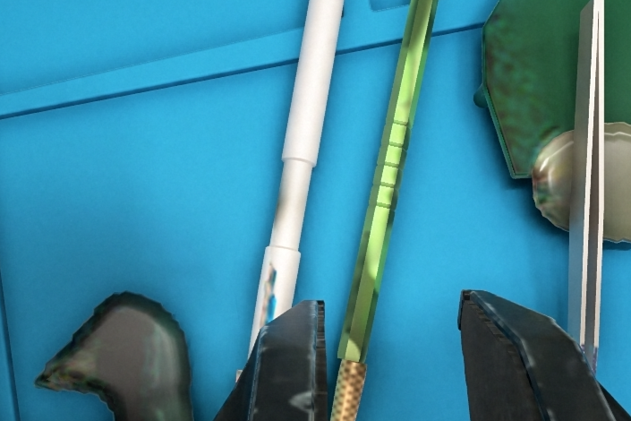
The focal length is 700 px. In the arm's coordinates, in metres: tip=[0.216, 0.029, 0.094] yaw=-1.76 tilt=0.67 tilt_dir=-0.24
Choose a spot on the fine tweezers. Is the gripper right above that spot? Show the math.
Fine tweezers: at (582, 328)
Going straight down, the gripper lands at: (357, 317)
Error right in the picture: about 0.049 m
Error up in the picture: about -0.002 m
Picture right, in the arm's axes = (cos(yaw), sin(yaw)) = (cos(-1.76), sin(-1.76)) = (-0.188, -0.982)
Picture up, in the arm's axes = (-sin(yaw), cos(yaw)) = (0.982, -0.188)
Move = error right * picture right + error up * picture up = 0.049 * (-0.188, -0.982) + (-0.002) * (0.982, -0.188) = (-0.011, -0.048) m
Goal = tip + move = (0.216, 0.029) + (-0.011, -0.048) = (0.205, -0.019) m
Distance to move = sqrt((-0.011)^2 + (-0.048)^2) = 0.049 m
Lined up (within 0.02 m)? 0.049 >= 0.02, so no
